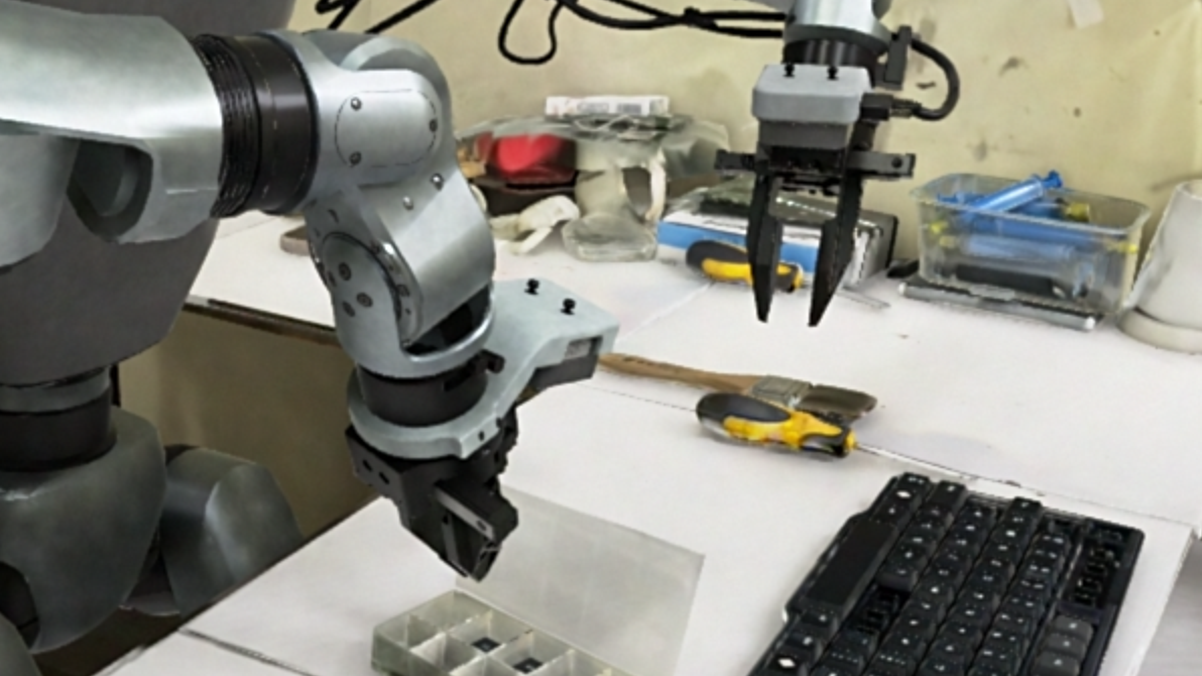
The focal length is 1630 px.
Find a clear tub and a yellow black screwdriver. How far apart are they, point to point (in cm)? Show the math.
Clear tub: at (1090, 257), depth ≈ 116.6 cm
Yellow black screwdriver: at (757, 418), depth ≈ 97.2 cm
Gap in the image plane ≈ 30.1 cm
Depth gap = 116.6 − 97.2 = 19.4 cm
Distance = √(gap in the image plane² + depth gap²) = √(30.1² + 19.4²) = 35.8 cm
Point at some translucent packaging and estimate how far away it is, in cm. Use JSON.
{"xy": [593, 150], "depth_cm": 136.7}
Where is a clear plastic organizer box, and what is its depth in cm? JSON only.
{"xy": [650, 580], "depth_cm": 69.0}
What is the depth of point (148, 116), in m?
0.465
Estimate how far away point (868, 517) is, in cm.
86.2
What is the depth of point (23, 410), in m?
0.810
